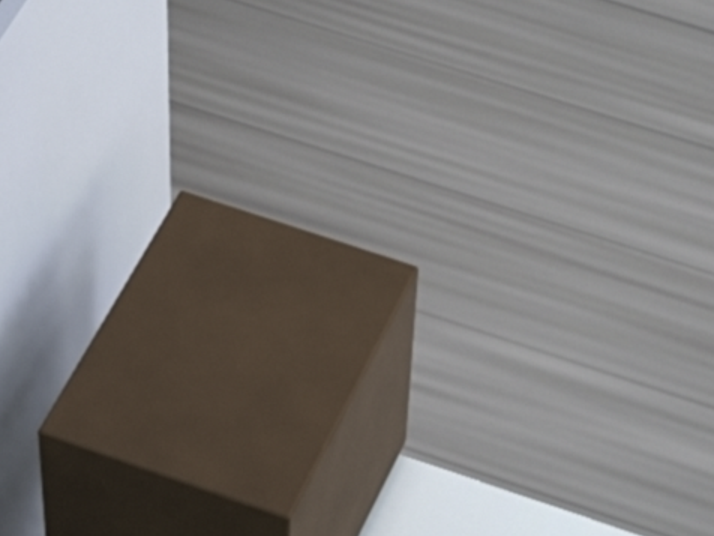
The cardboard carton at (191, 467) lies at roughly 7.6 feet from the camera.
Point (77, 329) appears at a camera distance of 8.5 feet.
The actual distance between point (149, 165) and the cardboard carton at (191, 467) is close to 1.3 feet.
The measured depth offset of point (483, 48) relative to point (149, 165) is 4.3 feet.
